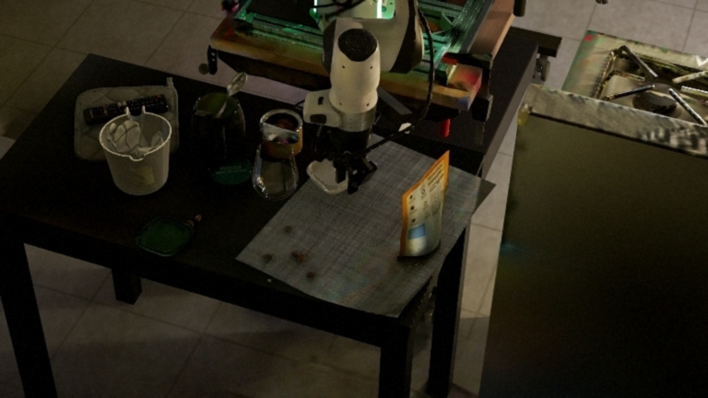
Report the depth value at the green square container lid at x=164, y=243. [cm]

Estimated at 244cm.

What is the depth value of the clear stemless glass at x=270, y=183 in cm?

248cm from the camera.

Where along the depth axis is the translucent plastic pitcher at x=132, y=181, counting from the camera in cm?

I'd say 249cm.

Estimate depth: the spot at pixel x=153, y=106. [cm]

267cm or so.

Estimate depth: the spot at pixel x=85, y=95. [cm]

I'd estimate 272cm.

